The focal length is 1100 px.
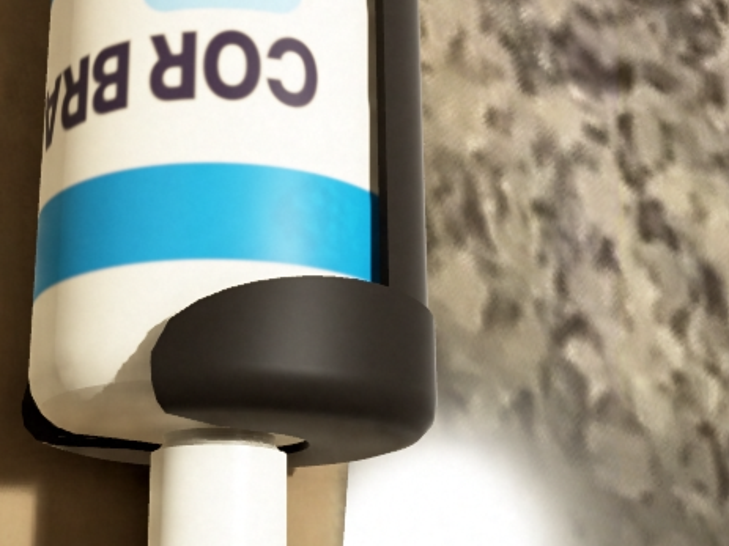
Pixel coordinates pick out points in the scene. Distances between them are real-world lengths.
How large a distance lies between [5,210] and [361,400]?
0.073 metres

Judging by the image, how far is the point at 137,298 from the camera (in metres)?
0.117

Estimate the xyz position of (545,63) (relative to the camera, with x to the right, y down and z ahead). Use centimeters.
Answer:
(3.6, -4.2, 22.9)

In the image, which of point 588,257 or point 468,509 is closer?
point 468,509

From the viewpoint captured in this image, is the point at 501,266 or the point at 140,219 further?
the point at 501,266

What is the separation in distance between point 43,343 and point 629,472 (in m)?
0.123

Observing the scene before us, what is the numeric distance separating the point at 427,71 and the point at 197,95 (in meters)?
0.103

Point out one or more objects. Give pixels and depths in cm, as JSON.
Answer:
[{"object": "black caulking gun", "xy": [328, 373], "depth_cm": 11.5}]

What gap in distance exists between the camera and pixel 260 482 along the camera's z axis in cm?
12.7

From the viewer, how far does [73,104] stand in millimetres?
130

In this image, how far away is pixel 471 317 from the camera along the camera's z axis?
0.677 ft

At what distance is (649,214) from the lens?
0.743 feet

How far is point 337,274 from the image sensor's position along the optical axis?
4.84 inches

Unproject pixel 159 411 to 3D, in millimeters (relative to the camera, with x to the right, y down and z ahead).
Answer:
(-23, 16, 121)

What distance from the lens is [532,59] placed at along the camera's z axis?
0.229 m

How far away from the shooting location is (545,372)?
208mm

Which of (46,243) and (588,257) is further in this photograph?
(588,257)
